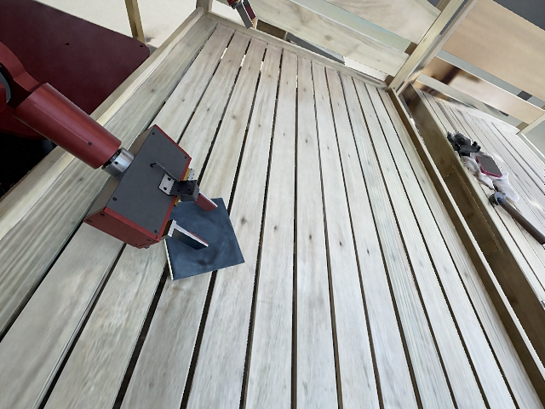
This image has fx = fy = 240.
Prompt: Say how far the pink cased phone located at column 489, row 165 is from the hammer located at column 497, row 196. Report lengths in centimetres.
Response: 19.4

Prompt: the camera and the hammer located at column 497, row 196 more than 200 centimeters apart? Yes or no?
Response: no

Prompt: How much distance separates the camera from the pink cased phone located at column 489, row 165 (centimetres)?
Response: 105.7

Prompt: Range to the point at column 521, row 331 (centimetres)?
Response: 51.0

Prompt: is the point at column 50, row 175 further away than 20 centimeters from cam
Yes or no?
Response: yes

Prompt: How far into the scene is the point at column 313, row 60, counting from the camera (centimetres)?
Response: 112.1

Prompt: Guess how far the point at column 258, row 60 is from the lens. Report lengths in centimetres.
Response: 91.8

